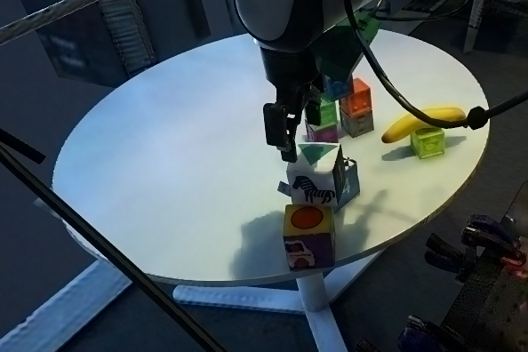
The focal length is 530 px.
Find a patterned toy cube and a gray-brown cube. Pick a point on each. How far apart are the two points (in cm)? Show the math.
Patterned toy cube: pixel (318, 184), depth ≈ 84.2 cm
Gray-brown cube: pixel (353, 124), depth ≈ 113.5 cm
Gap across the image ≈ 13.4 cm
Depth gap = 113.5 − 84.2 = 29.3 cm
Distance = √(gap across the image² + depth gap²) = √(13.4² + 29.3²) = 32.2 cm
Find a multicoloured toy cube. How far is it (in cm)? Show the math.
Pixel: (314, 233)
Edge pixels: (309, 205), (309, 269)
Apparent size = 269 − 205 = 64 px
True size ≈ 10.4 cm
Depth = focal length × true size ÷ apparent size = 530 × 10.4 ÷ 64 = 86.1 cm
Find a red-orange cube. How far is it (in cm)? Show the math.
Pixel: (348, 105)
Edge pixels: (345, 112), (368, 86)
Apparent size = √((368 − 345)² + (112 − 86)²) = 35 px
True size ≈ 7.5 cm
Depth = focal length × true size ÷ apparent size = 530 × 7.5 ÷ 35 = 113.6 cm
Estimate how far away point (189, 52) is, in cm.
159.9
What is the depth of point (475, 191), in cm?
206.2
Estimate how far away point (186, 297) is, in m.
1.775
